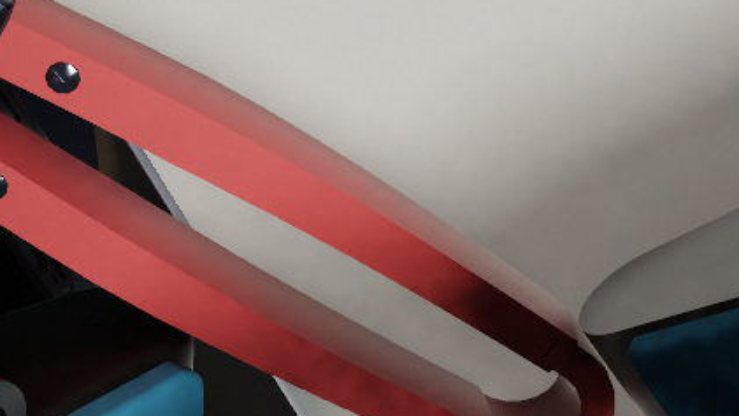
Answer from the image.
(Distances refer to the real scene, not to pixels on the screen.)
The vector from pixel 62,371 to pixel 703,350 has a length of 5.7 centimetres.
From where the picture was taken, pixel 230,102 is about 12.0 centimetres away.
Along the camera's viewing axis, pixel 703,350 is 12.0 centimetres out.
Seen from the camera, pixel 699,406 lies at a depth of 12.4 centimetres.
Comparing pixel 150,195 with pixel 62,371, the nearer to the camera is pixel 62,371.
A straight line from pixel 150,195 to pixel 376,348 would be 43.3 centimetres long.
Measured from the camera, the farther of pixel 148,93 and pixel 376,348 is pixel 376,348.
